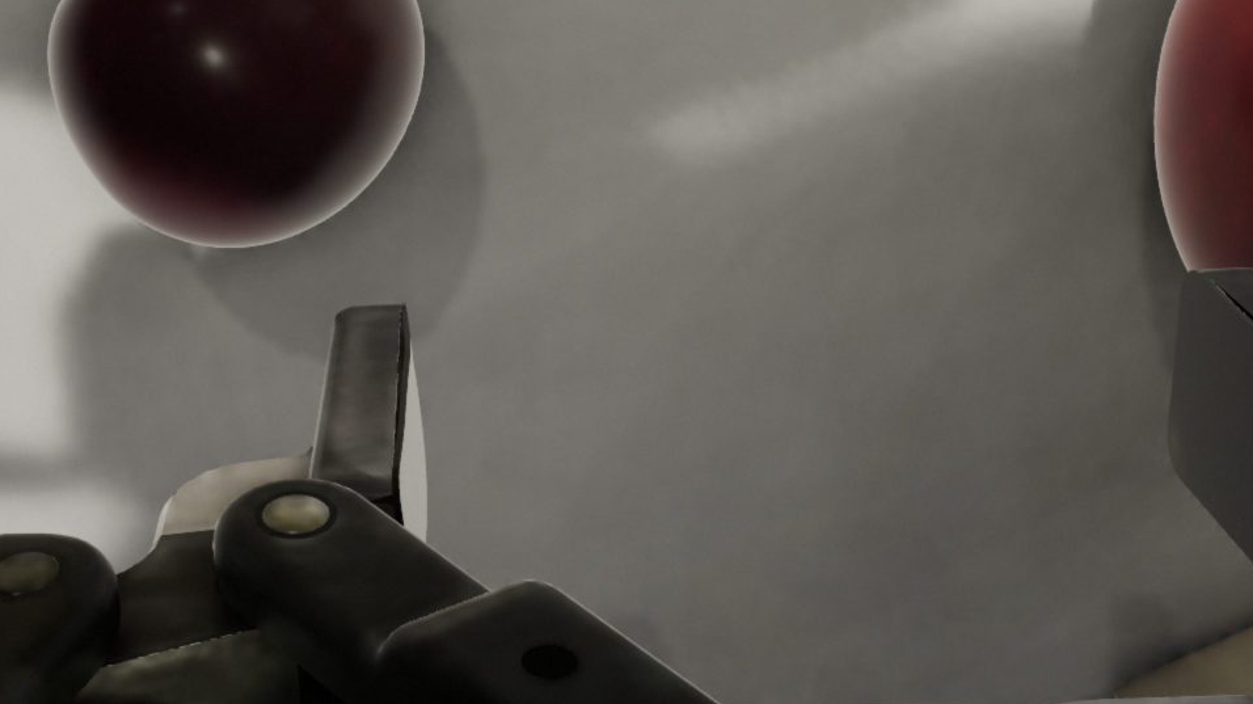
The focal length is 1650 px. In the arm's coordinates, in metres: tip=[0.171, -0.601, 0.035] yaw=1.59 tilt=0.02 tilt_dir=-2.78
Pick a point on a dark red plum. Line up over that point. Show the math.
Dark red plum: at (172, 100)
Going straight down, the gripper lands at: (667, 103)
Offset right in the picture: about -0.069 m
Offset up in the picture: about 0.017 m
Picture right, in the arm's axes = (cos(yaw), sin(yaw)) = (cos(1.59), sin(1.59)) = (-0.019, 1.000)
Picture up, in the arm's axes = (-sin(yaw), cos(yaw)) = (-1.000, -0.019)
Move = offset right * picture right + offset up * picture up = -0.069 * (-0.019, 1.000) + 0.017 * (-1.000, -0.019) = (-0.016, -0.069) m
Target = tip + move = (0.171, -0.601) + (-0.016, -0.069) = (0.155, -0.670) m
Distance to move = sqrt((-0.016)^2 + (-0.069)^2) = 0.071 m
Already lined up (within 0.02 m)? 0.071 >= 0.02, so no
